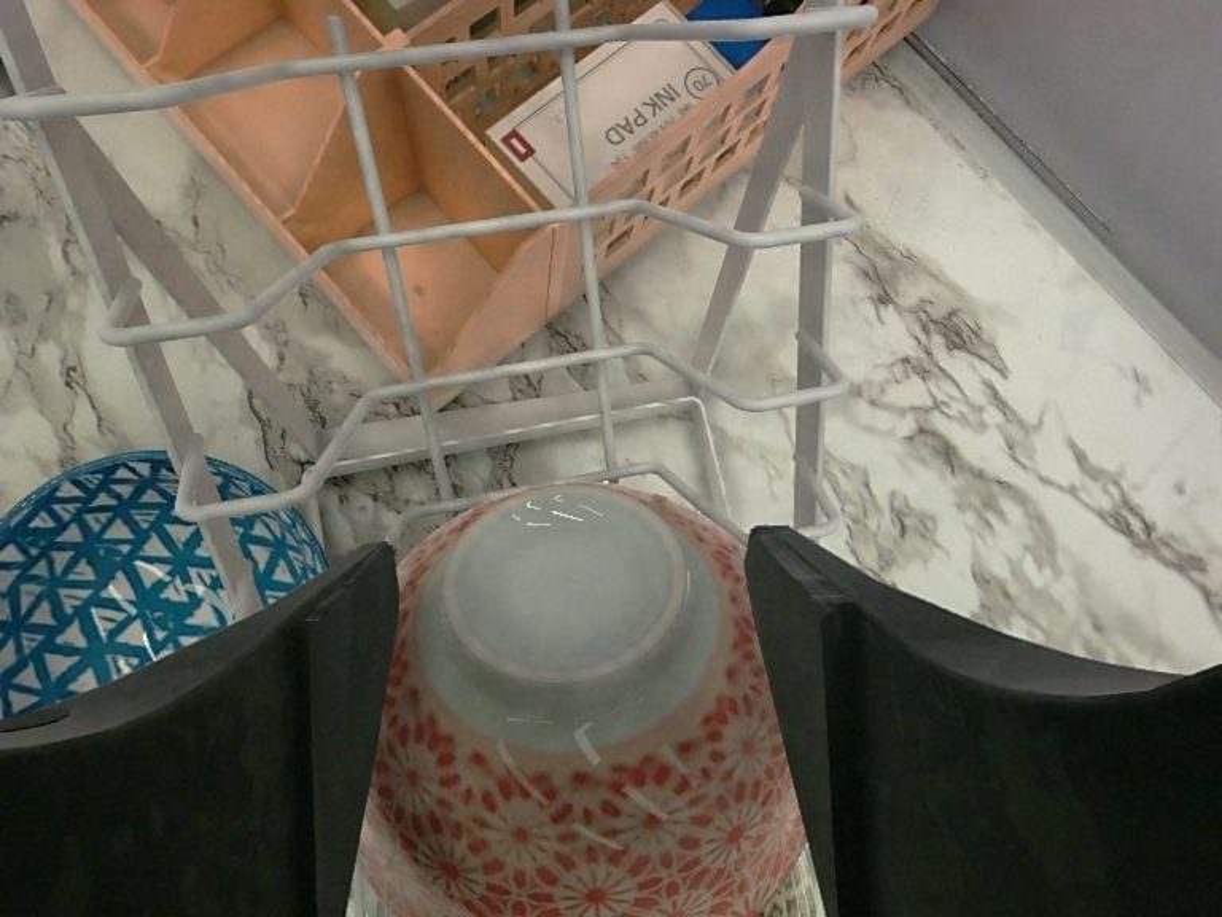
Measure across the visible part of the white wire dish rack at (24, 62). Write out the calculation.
Physical size ~ 16.0 cm
Opposite edges: (108, 311), (830, 311)
Size in pixels = 830 - 108 = 722 px
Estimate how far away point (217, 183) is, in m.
0.336
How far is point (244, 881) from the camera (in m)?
0.090
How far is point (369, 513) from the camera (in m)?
0.318
